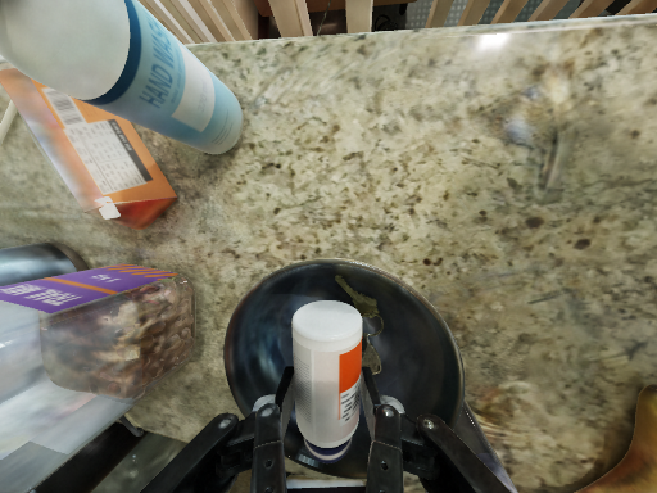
[request] How far is the keys seen at x=362, y=307 away from the spot at pixel x=517, y=122?
(a) 20.5cm
(b) 12.7cm
(c) 33.0cm
(d) 7.9cm
[reply] (a)
[request] Please tell me the depth of the keys seen at x=362, y=307 as seen from the camera.
(a) 19.1cm
(b) 60.6cm
(c) 34.0cm
(d) 108.0cm
[reply] (a)
[request] Measure the spot at pixel x=435, y=245 to the spot at pixel x=472, y=249, straight line.
(a) 2.2cm
(b) 1.1cm
(c) 1.6cm
(d) 3.2cm
[reply] (d)
